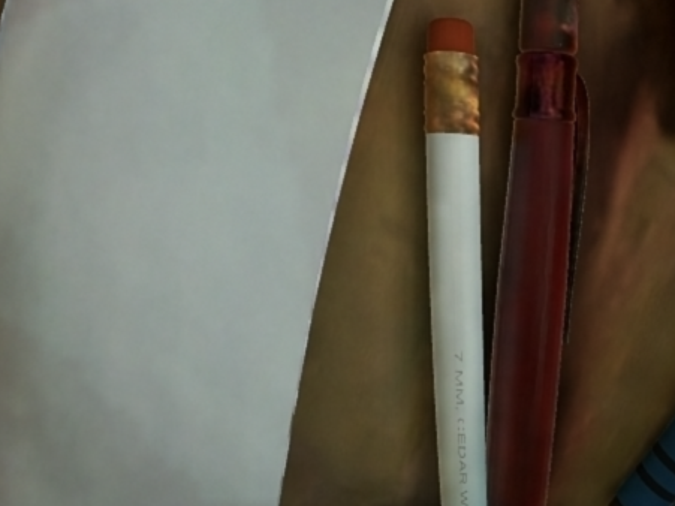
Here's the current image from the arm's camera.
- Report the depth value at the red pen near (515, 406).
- Maybe 8.1 centimeters.
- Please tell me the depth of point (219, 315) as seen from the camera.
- About 6.3 centimeters from the camera.
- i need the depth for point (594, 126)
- The camera is 8.0 centimeters from point (594, 126).
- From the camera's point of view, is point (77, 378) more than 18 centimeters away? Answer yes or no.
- no
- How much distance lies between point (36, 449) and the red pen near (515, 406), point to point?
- I get 7.9 centimeters.
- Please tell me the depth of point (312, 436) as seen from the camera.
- Its depth is about 9.6 centimeters.
